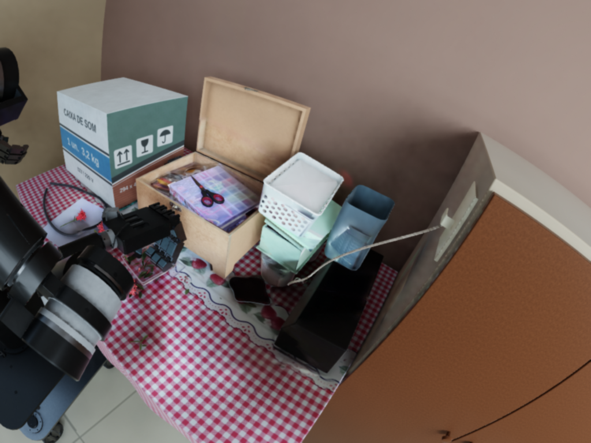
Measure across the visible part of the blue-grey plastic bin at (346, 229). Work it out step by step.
Physical size ≈ 9.8 cm
Edge pixels: (337, 217), (376, 236)
Apparent size = sqrt((376 - 337)^2 + (236 - 217)^2) = 43 px
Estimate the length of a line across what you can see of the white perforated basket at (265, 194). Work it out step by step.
Physical size ≈ 14.3 cm
Edge pixels: (269, 174), (324, 209)
Apparent size = sqrt((324 - 269)^2 + (209 - 174)^2) = 65 px
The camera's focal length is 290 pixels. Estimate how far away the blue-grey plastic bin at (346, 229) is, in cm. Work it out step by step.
Depth = focal length * physical size / apparent size = 290 * 9.8 / 43 = 66.1 cm
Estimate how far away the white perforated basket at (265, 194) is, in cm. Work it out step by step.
Depth = focal length * physical size / apparent size = 290 * 14.3 / 65 = 63.8 cm
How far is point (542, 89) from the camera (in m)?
0.479
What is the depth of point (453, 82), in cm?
60.8
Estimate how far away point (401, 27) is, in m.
0.611
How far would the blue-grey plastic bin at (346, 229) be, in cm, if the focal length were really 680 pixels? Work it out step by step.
Depth = focal length * physical size / apparent size = 680 * 9.8 / 43 = 155.0 cm
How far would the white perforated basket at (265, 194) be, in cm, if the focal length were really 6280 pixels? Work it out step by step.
Depth = focal length * physical size / apparent size = 6280 * 14.3 / 65 = 1381.6 cm
